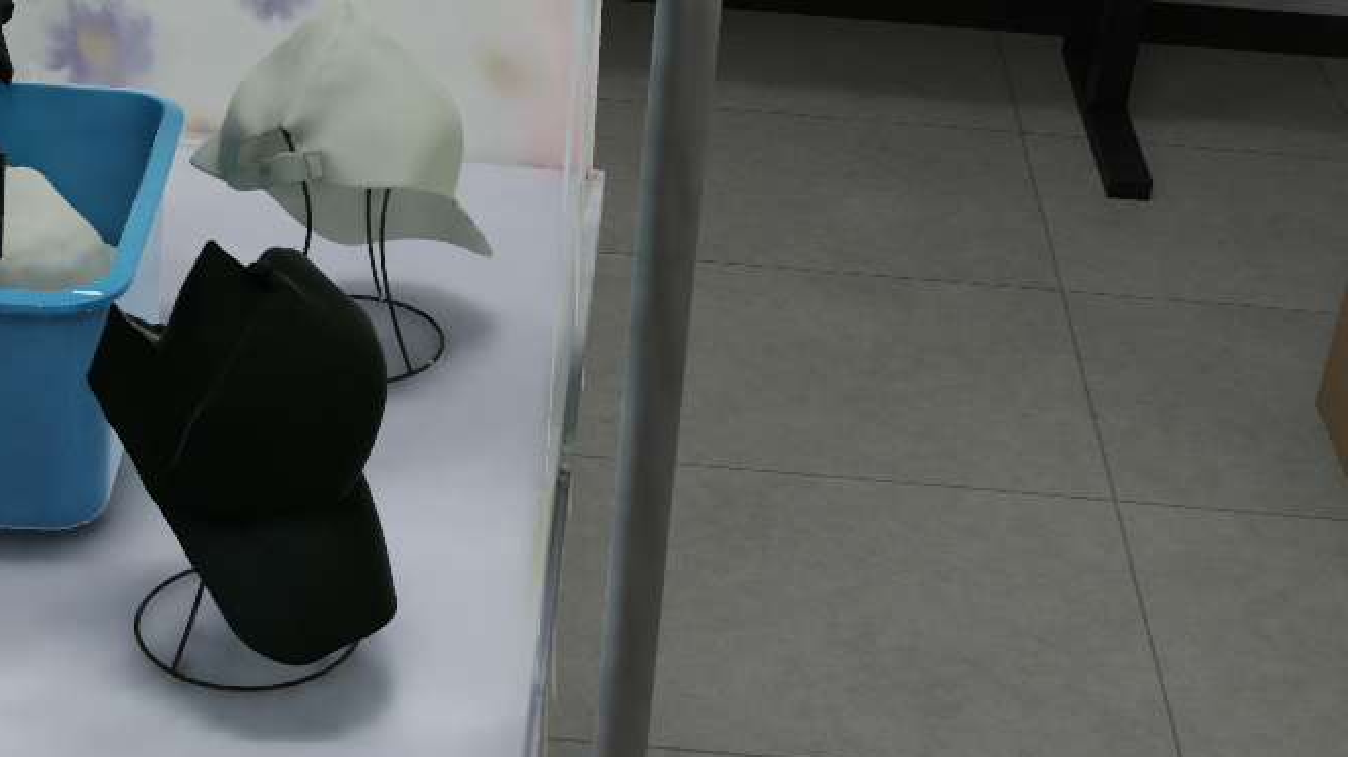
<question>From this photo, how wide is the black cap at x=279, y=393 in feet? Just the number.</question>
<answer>0.5</answer>
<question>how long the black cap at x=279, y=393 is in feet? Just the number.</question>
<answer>0.7</answer>
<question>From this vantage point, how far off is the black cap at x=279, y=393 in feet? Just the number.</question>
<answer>4.3</answer>
